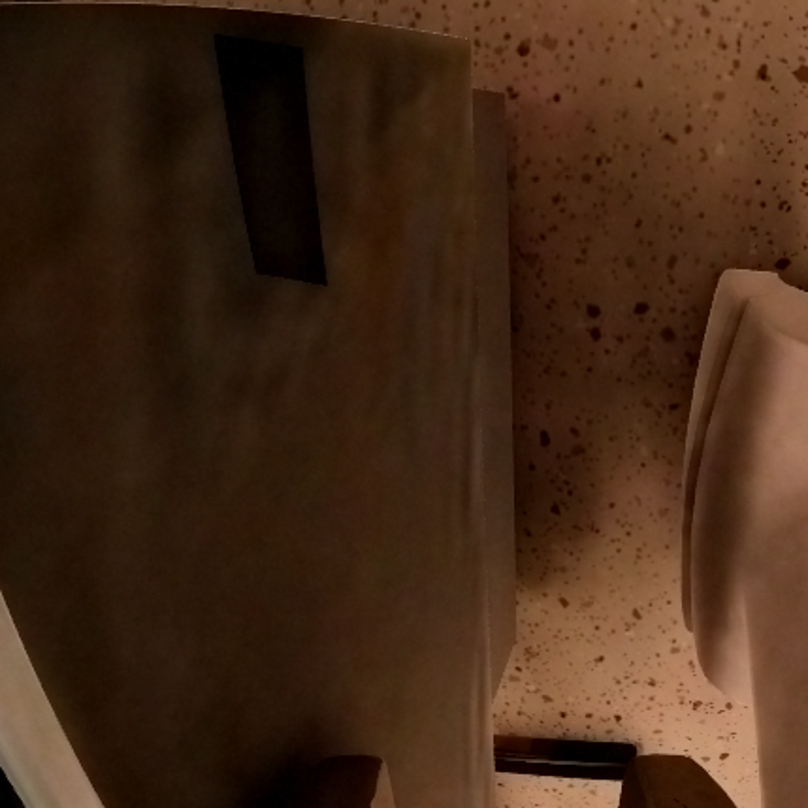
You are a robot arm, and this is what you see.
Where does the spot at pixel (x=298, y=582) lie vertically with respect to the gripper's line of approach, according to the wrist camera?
Up 3.9cm.
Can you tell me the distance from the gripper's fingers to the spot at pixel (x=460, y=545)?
8.7cm.
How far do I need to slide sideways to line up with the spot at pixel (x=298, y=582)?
Left 3.2cm.
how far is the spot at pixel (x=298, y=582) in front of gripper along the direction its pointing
0.9cm.
